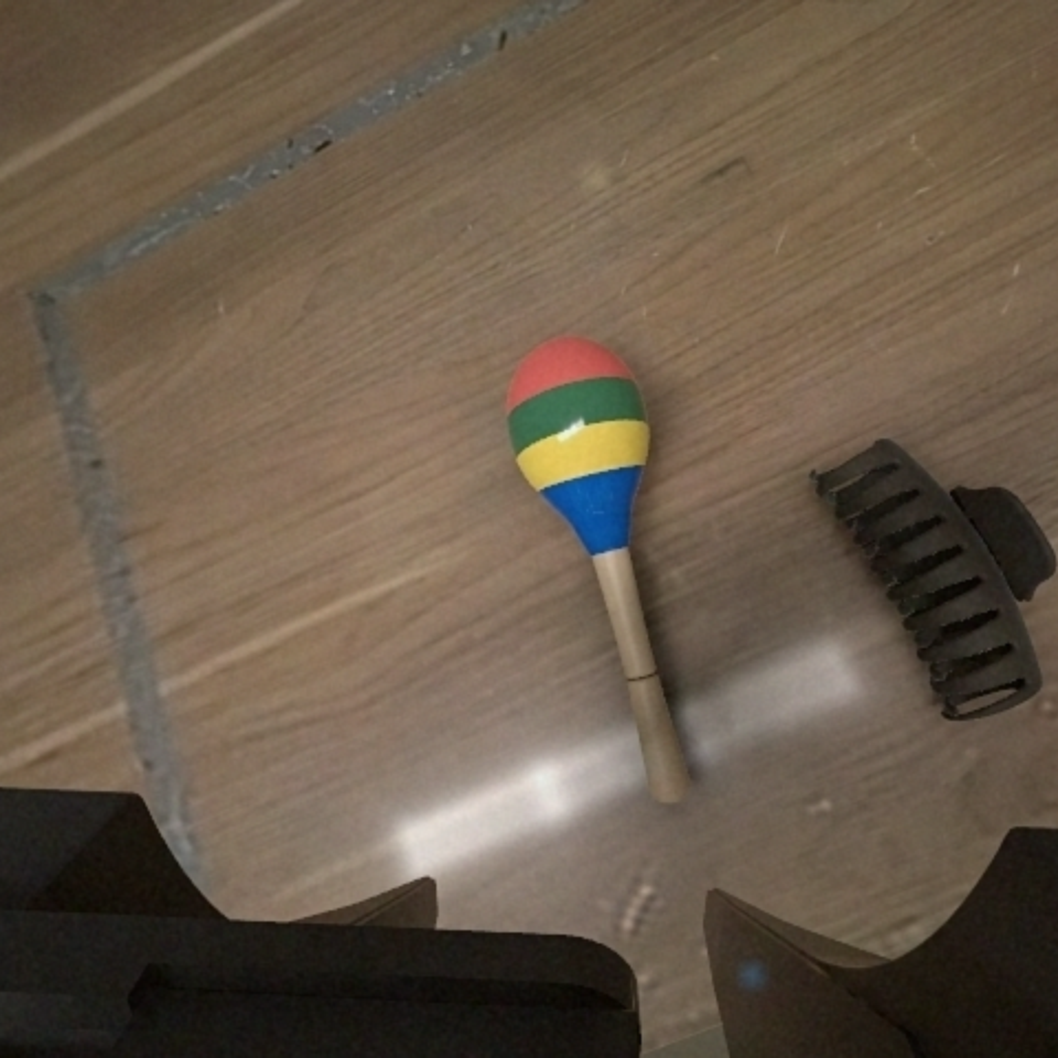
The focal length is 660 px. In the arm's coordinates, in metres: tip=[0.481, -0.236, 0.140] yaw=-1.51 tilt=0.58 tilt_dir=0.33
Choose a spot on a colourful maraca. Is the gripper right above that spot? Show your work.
Colourful maraca: at (578, 389)
Where the gripper would land: (626, 788)
Gap right in the image ≈ -0.014 m
Gap up in the image ≈ 0.151 m
Image right, in the arm's axes = (cos(yaw), sin(yaw)) = (cos(-1.51), sin(-1.51)) = (0.061, -0.998)
Image up, in the arm's axes = (-sin(yaw), cos(yaw)) = (0.998, 0.061)
Move = gap right * image right + gap up * image up = -0.014 * (0.061, -0.998) + 0.151 * (0.998, 0.061) = (0.150, 0.023) m
Goal = tip + move = (0.481, -0.236) + (0.150, 0.023) = (0.631, -0.213) m
Length of the move = sqrt(0.150^2 + 0.023^2) = 0.152 m
Lined up (within 0.02 m)? 0.152 >= 0.02, so no
